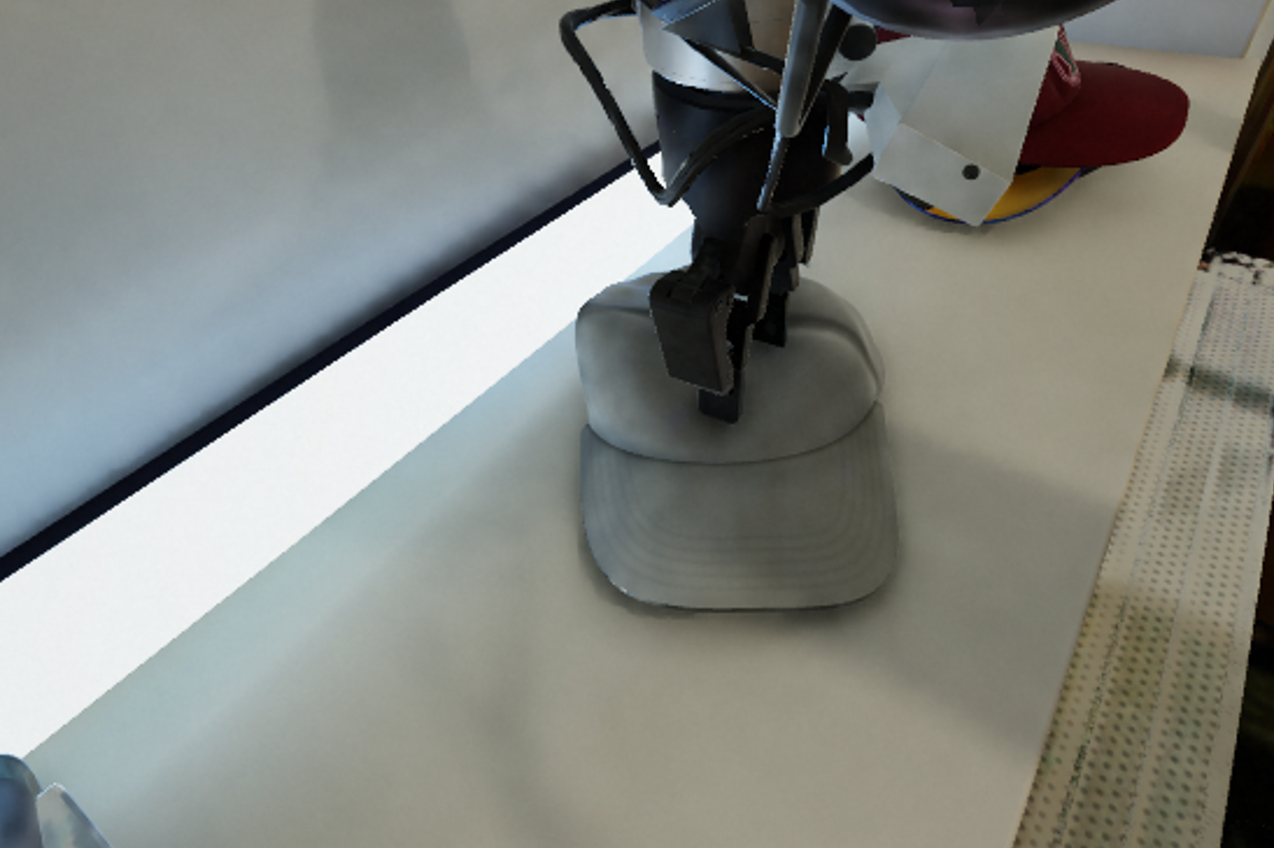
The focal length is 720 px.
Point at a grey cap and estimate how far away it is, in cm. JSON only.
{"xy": [807, 499], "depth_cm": 35.2}
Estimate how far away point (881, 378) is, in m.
0.435
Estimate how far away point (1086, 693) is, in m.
0.457
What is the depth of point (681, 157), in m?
0.282
